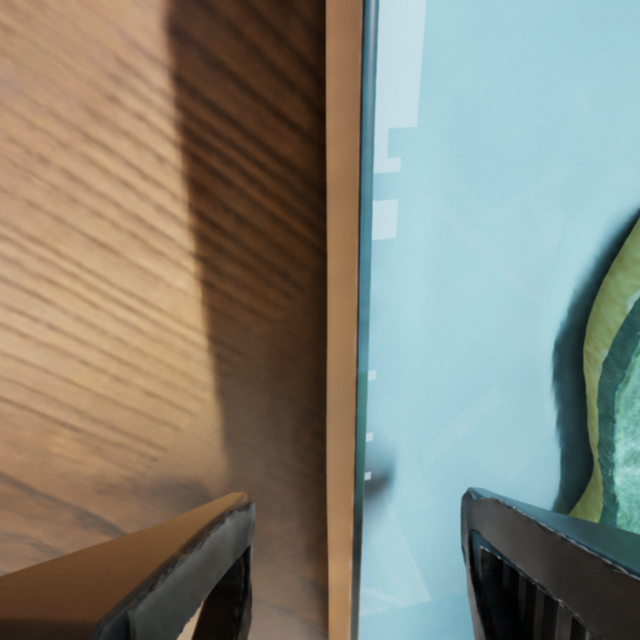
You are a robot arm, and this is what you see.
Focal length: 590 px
Input: How far would the fingers have to move in a straight line to touch pixel (x=497, y=314)? Tell me briefly.
Output: Something like 5.2 cm.
Input: Under 3 cm from my fingertips to pixel (x=203, y=320)? Write 1 for yes and 0 for no.
Output: 0
Input: Determine the axial distance between the fingertips and pixel (x=537, y=376). Tell me briefly.
Output: Pixel (x=537, y=376): 2.2 cm.
Input: Is pixel (x=537, y=376) positioned to the left or right of the gripper in this frame? Tell me briefly.
Output: Confirmed: right.
